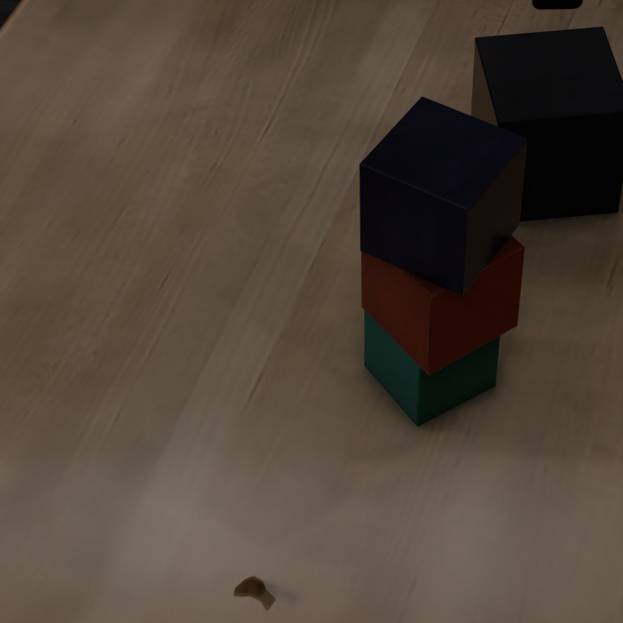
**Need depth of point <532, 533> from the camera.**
0.715m

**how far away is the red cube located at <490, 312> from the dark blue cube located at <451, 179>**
0.083m

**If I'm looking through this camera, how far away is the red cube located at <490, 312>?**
0.715m

